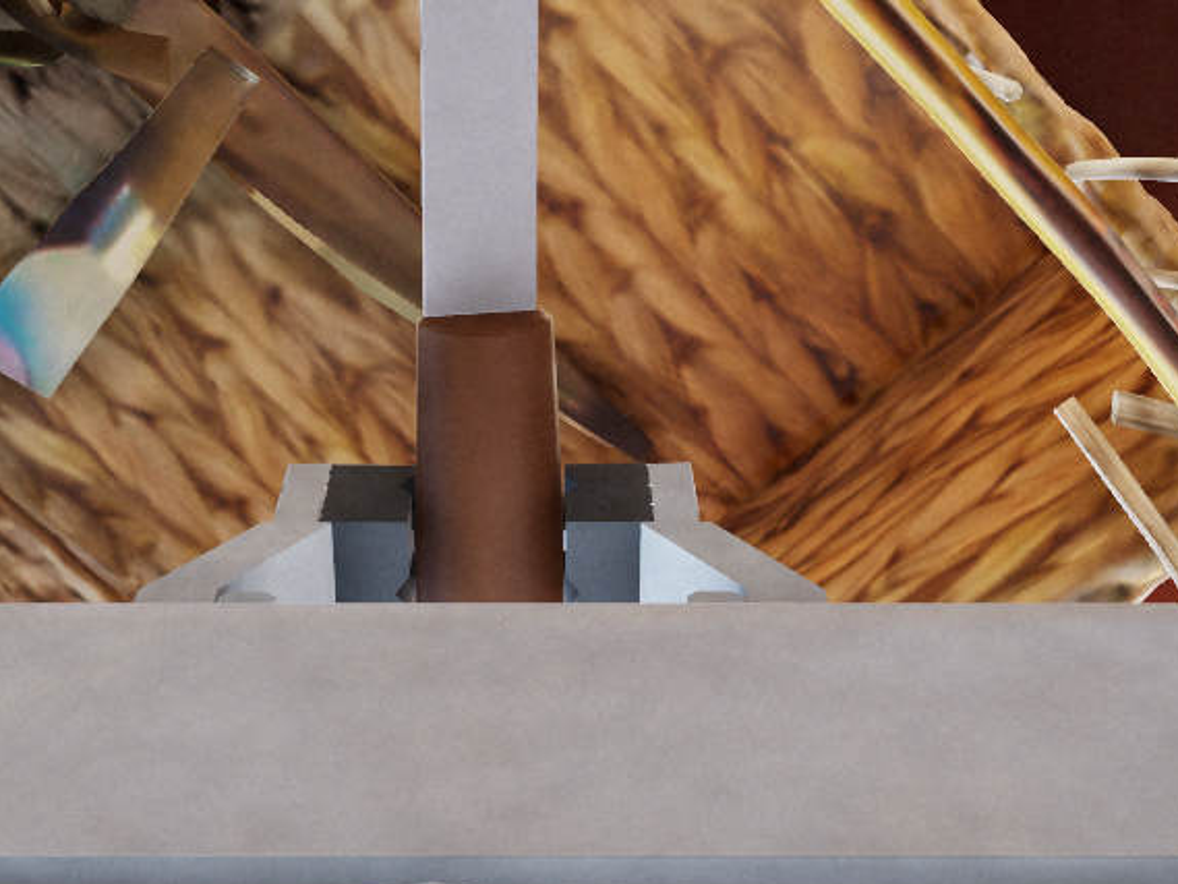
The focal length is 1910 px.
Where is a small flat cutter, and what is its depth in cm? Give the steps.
Position in the image: (7, 332)
Edges: (78, 191), (155, 246)
Size in the image = √((155 - 78)² + (246 - 191)²) = 95 px
True size ≈ 2.0 cm
Depth = focal length × true size / size in the image = 1910 × 2.0 / 95 = 40.2 cm
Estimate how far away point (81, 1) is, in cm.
42.2
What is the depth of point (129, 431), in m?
0.466
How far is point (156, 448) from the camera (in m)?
0.468
